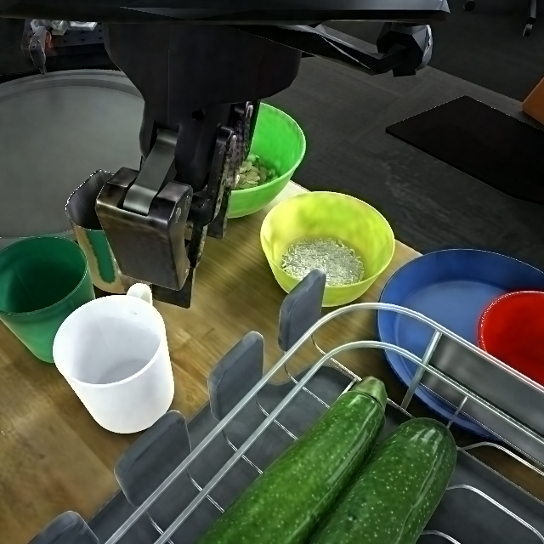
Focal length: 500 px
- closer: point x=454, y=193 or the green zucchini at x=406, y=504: the green zucchini at x=406, y=504
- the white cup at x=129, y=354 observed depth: 40 cm
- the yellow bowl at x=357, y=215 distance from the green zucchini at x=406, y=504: 29 cm
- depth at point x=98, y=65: 72 cm
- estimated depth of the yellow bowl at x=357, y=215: 48 cm
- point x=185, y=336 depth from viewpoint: 43 cm
